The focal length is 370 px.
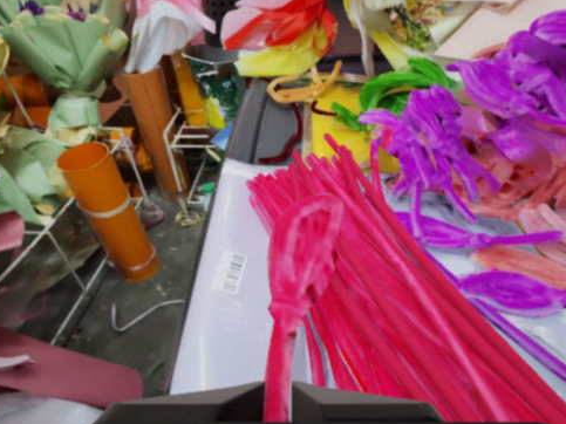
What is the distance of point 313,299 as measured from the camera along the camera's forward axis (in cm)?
16.7

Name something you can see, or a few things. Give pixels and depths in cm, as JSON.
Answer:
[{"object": "bouquet", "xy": [274, 38], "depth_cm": 65.0}, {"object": "orange tube vase", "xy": [97, 196], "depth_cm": 75.8}, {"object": "loose purple petal", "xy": [510, 285], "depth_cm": 25.6}, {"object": "pink pipe cleaner petal", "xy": [298, 246], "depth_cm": 17.3}]

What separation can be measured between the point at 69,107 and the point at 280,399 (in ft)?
3.37

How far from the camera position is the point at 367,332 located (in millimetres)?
204

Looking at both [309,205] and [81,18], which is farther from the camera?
[81,18]

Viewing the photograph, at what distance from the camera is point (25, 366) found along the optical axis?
1.523 ft

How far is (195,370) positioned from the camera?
0.21 m

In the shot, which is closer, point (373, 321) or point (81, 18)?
point (373, 321)

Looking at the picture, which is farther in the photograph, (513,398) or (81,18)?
(81,18)

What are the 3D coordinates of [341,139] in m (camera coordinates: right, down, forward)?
(0.072, -0.089, 0.451)

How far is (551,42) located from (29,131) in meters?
0.87

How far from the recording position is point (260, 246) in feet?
0.96

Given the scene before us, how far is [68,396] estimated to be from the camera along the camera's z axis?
48.6 centimetres

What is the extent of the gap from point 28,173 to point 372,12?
715 millimetres

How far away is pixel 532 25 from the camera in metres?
0.29

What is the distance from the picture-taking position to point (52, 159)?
0.77m

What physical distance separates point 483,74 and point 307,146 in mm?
206

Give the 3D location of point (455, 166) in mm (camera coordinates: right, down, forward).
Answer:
(147, -38, 311)
